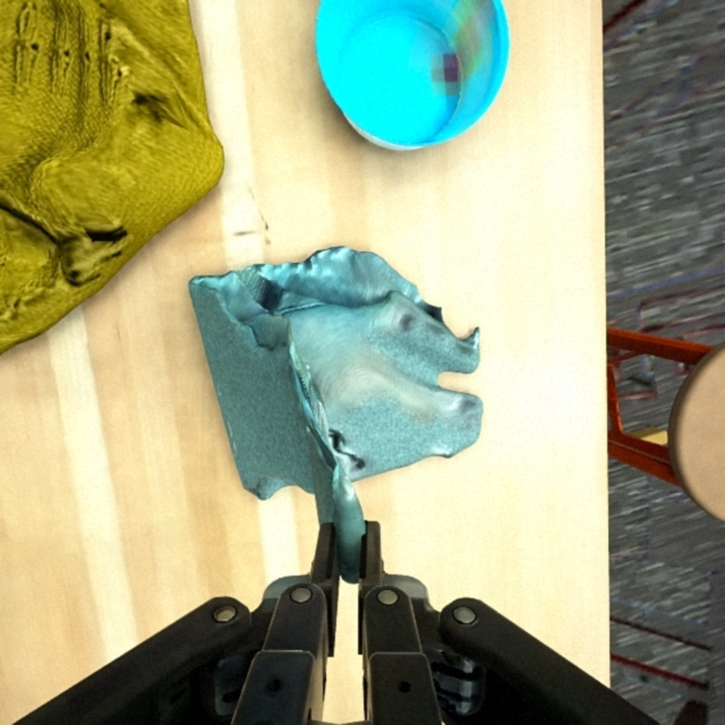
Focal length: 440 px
Measured from the camera, is the point at (571, 414) farther than the point at (112, 263)? (Y/N)
Y

Measured from the camera, is the point at (246, 630) farther than the light blue cloth near (295, 361)? (Y/N)
N

Measured from the camera, is the point at (324, 496) farther than the point at (104, 708)? (Y/N)
Y

